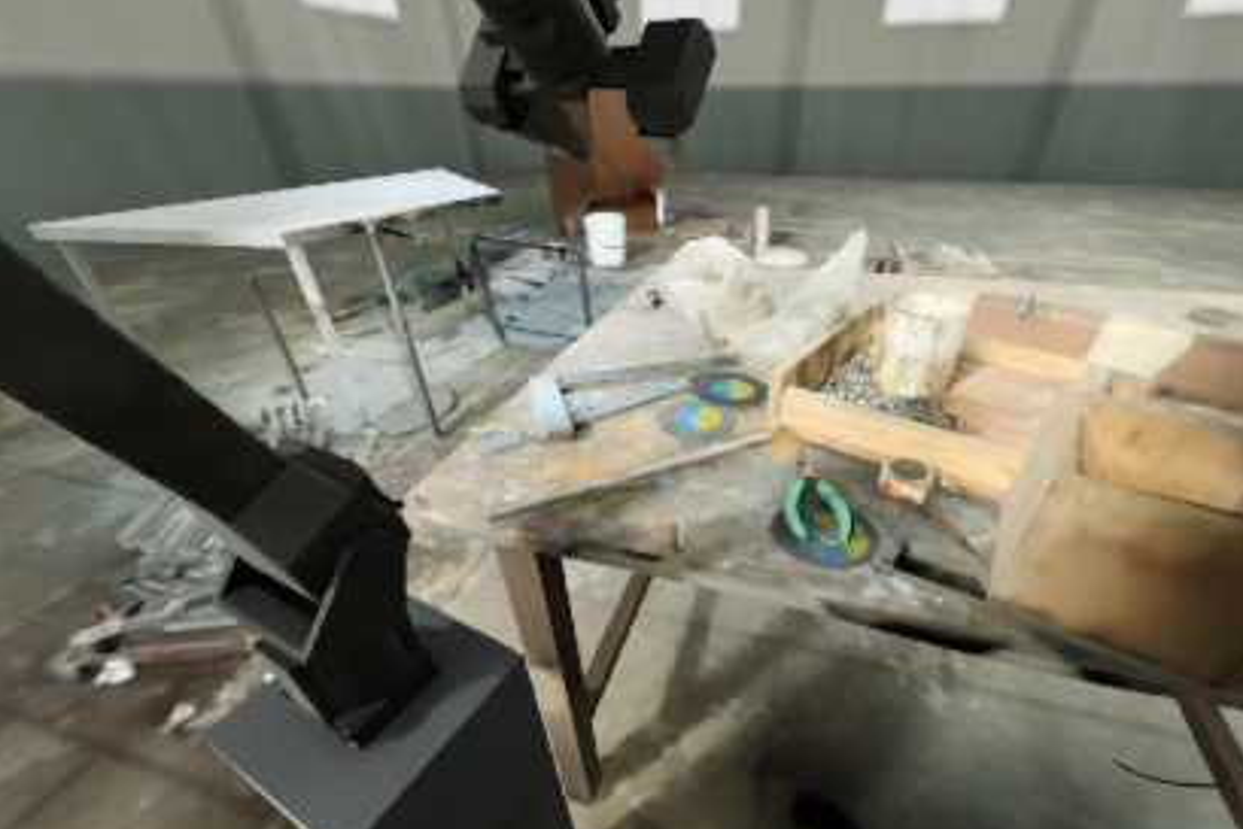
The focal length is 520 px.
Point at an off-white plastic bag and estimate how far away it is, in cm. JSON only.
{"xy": [721, 274], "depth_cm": 73.5}
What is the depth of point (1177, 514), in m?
0.295
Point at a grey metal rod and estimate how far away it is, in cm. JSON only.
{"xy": [694, 460], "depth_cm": 54.6}
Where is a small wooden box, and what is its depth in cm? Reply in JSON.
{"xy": [1138, 526], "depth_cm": 31.0}
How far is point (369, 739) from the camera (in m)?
0.317
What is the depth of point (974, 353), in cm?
72.3
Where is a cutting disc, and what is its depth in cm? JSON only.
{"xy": [870, 542], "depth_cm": 45.5}
